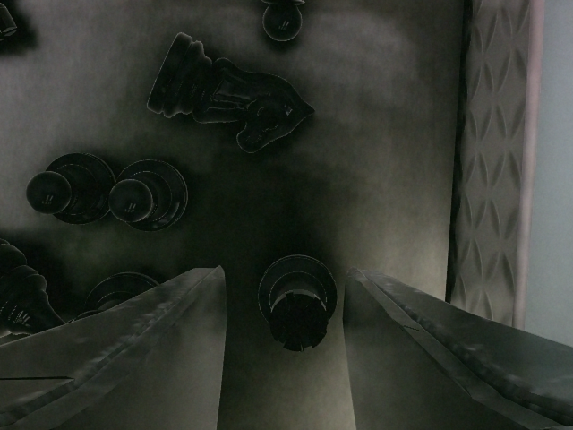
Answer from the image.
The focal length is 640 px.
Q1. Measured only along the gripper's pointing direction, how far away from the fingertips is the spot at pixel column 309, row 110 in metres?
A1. 0.047 meters

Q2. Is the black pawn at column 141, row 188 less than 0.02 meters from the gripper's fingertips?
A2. no

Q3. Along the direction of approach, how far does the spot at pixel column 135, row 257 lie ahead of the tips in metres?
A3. 0.031 meters

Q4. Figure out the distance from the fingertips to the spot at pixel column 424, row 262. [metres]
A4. 0.055 meters

